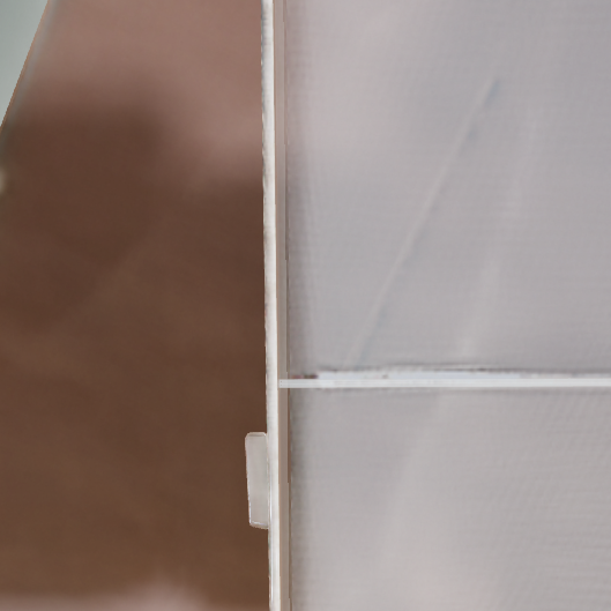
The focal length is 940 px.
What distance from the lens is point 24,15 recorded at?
668 mm

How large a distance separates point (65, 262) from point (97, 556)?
4.1cm

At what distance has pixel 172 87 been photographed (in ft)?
0.418

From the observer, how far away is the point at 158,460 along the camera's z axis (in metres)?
0.130

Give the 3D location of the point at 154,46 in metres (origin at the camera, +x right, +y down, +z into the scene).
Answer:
(-0.020, -0.032, 0.127)

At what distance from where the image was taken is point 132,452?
0.425 ft

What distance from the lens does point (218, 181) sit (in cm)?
12.8

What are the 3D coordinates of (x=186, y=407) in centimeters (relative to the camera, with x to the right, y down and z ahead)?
(-1.7, 1.4, 12.9)

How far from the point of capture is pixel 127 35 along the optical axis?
0.127 m

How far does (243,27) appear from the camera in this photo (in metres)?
0.127

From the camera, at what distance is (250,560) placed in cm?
13.0

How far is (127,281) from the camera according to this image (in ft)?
0.421

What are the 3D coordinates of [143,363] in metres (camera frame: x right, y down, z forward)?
(-0.022, 0.008, 0.129)
